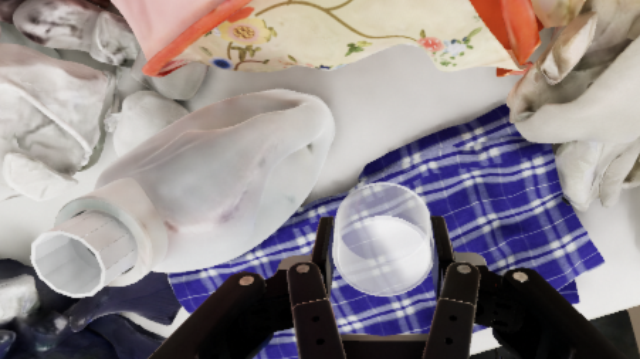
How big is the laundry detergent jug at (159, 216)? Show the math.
True span ≈ 23.6 cm
Edges: (45, 283), (331, 116)
Span in pixels = √((331 - 45)² + (283 - 116)²) = 331 px
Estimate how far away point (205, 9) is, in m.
0.252
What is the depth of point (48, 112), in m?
0.381
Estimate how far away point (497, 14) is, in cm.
35.6
